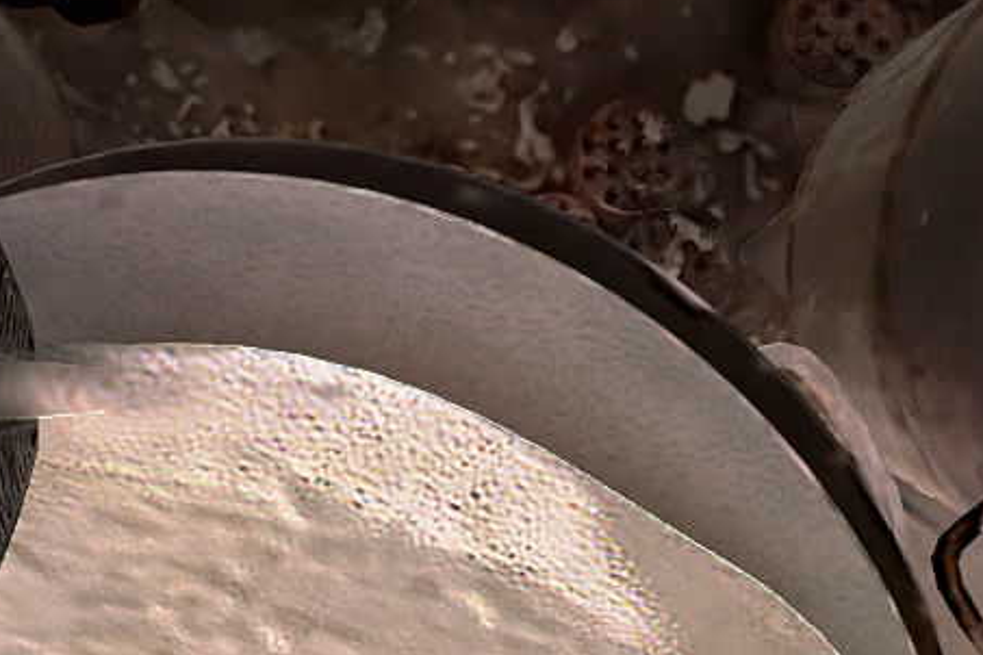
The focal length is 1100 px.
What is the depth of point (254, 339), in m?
0.28
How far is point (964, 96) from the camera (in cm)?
45.4
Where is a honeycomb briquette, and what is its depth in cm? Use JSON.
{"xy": [667, 122], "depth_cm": 97.1}
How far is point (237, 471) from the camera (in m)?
0.22
